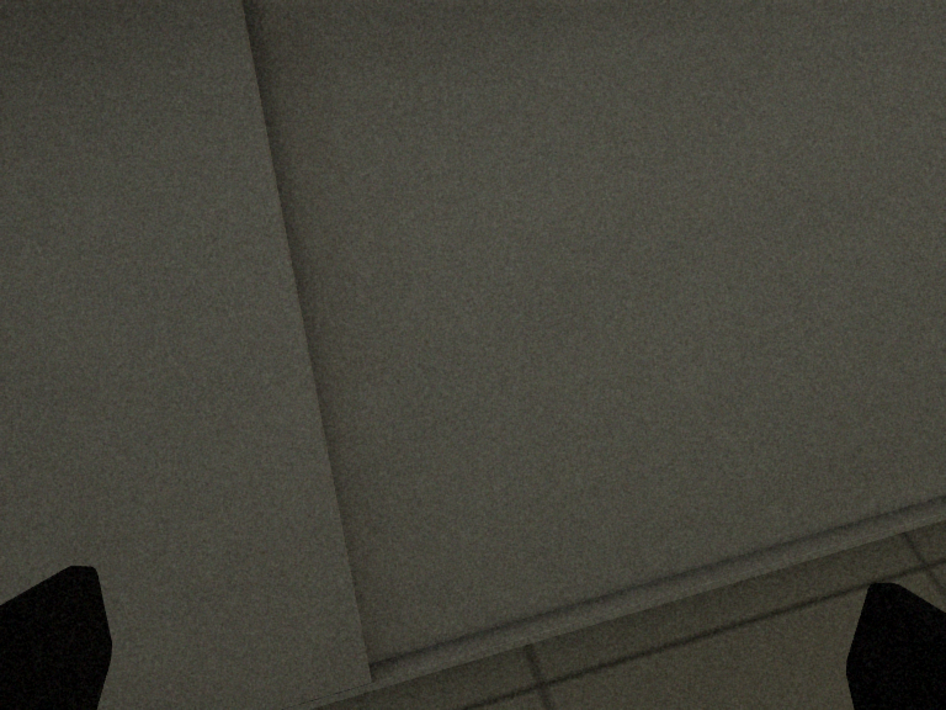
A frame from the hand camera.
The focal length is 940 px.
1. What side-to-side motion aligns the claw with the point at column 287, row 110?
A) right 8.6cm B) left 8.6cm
B
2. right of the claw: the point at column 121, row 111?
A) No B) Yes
A
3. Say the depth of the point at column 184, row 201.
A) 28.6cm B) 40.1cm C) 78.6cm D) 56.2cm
B
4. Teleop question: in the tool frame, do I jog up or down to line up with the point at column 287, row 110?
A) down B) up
A
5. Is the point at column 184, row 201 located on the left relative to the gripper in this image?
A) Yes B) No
A
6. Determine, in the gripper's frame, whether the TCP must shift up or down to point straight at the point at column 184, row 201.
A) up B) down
B
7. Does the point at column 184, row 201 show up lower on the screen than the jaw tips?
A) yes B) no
B
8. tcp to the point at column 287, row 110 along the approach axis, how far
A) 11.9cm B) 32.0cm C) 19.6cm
B
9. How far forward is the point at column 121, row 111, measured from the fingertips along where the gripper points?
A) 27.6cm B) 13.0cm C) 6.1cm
A
